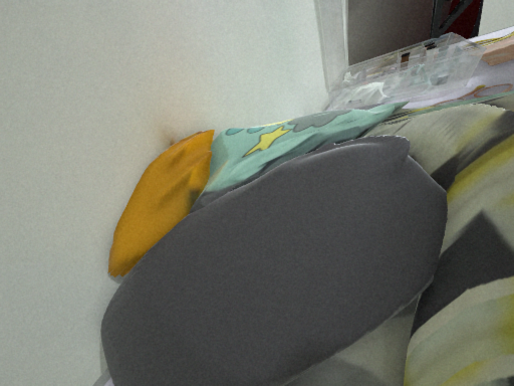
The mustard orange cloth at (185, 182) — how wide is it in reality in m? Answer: 0.061 m
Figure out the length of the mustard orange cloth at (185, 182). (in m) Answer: 0.180 m
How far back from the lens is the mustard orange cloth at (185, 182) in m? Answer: 0.173 m
